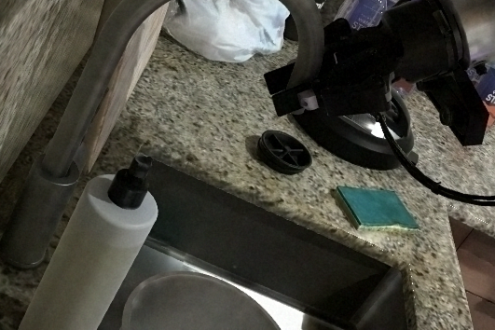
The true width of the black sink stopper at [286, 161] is 0.08 m.
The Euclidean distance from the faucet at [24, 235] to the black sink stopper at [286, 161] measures 0.47 m.
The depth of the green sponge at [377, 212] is 1.14 m.
